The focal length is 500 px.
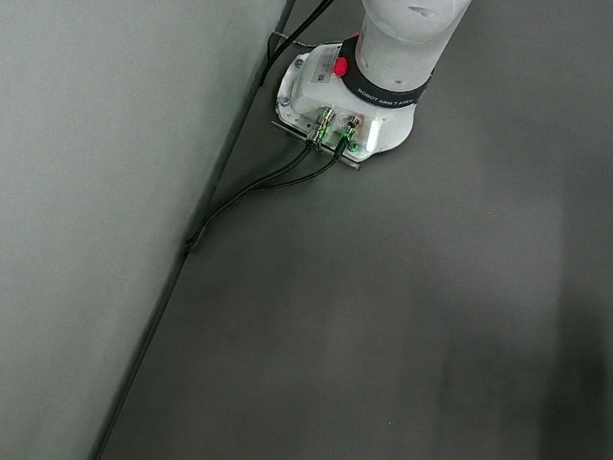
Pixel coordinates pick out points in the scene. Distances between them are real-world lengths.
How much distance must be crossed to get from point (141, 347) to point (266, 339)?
0.185 m

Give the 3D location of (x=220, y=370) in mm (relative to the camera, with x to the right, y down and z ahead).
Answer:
(-116, 189, 672)

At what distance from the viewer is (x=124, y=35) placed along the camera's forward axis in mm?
360

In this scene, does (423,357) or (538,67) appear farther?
(538,67)

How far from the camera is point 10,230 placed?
0.300 metres

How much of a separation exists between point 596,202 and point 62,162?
32.26 inches

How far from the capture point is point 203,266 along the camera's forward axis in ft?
2.351

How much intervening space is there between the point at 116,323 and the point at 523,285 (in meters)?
0.585

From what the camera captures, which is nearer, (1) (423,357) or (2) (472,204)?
(1) (423,357)

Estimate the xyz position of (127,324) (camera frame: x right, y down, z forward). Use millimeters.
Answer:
(-219, 116, 607)

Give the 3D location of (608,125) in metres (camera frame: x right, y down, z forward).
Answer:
(0.541, -0.187, 0.890)

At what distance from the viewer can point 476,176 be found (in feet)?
2.697

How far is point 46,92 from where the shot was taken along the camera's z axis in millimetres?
290

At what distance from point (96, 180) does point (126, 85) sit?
0.258ft

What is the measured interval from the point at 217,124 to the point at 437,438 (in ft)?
1.759

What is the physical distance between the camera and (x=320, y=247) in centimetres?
74.7

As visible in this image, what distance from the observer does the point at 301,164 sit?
2.594ft

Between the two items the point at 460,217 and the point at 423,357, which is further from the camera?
the point at 460,217

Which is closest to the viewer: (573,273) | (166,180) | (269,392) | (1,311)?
(1,311)

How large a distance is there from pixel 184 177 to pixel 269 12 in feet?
1.170

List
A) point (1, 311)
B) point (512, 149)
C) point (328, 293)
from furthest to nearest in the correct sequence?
point (512, 149) > point (328, 293) > point (1, 311)

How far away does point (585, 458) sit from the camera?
0.690m

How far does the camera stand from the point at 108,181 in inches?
16.40
